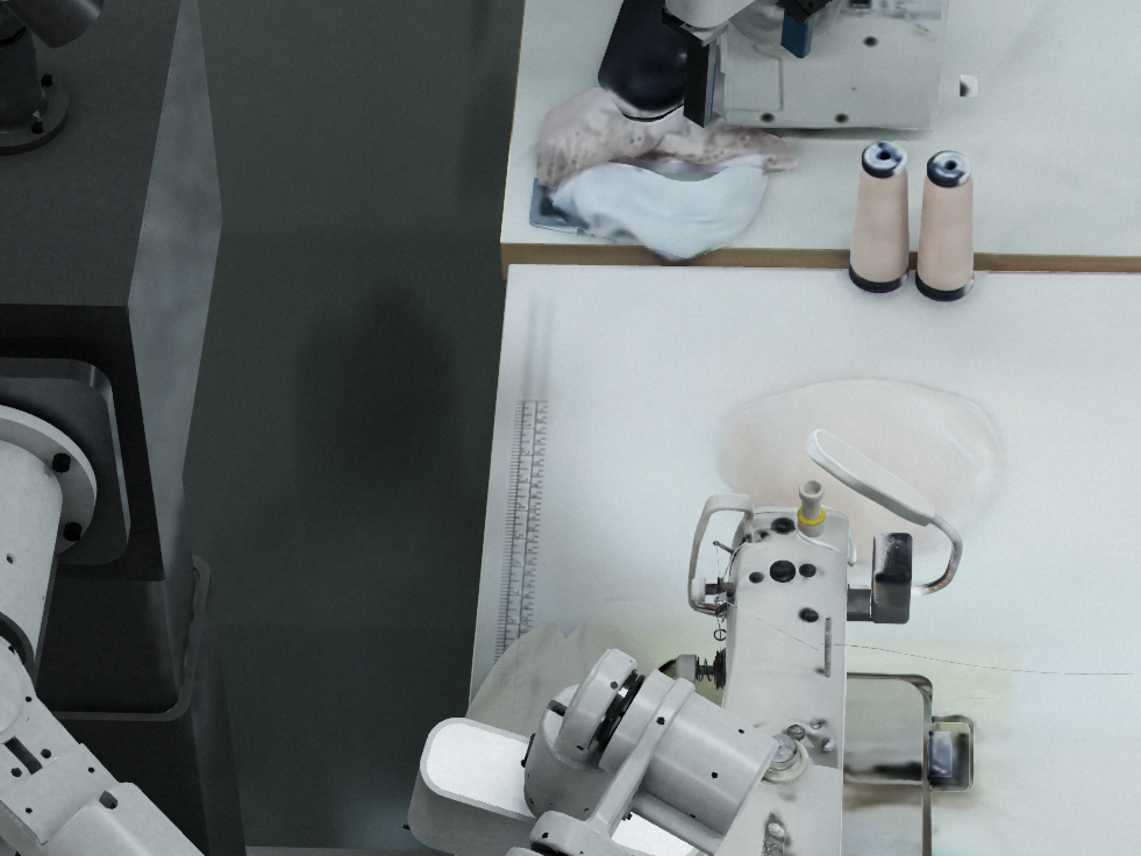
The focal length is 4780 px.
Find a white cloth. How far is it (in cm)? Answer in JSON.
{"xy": [715, 209], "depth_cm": 346.4}
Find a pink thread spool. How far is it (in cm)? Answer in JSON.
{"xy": [874, 213], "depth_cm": 337.4}
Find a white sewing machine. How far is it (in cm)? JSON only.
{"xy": [824, 764], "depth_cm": 284.8}
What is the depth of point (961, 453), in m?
3.281
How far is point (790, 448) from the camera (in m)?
3.269
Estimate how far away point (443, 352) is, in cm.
444.5
